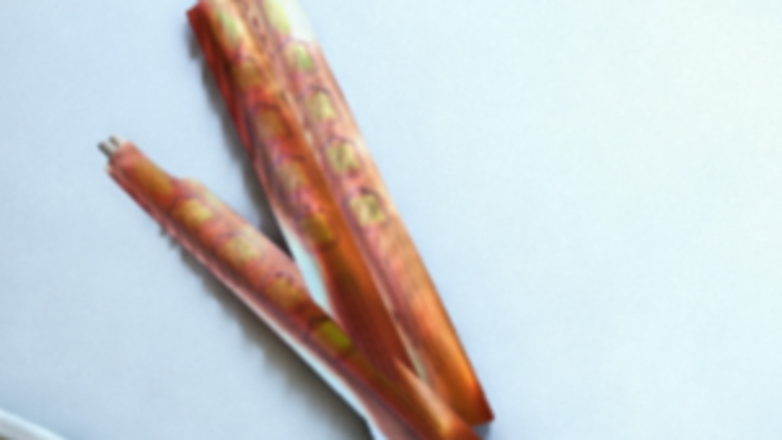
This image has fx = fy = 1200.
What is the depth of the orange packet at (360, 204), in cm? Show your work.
True size: about 2.1 cm
Endpoints: (342, 213), (388, 191)
Size in the image = sqrt((388 - 342)^2 + (213 - 191)^2) = 51 px
Depth = focal length * true size / size in the image = 1200 * 2.1 / 51 = 49.4 cm
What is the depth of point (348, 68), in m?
0.511
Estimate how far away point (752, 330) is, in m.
0.472
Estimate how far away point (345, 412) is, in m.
0.448
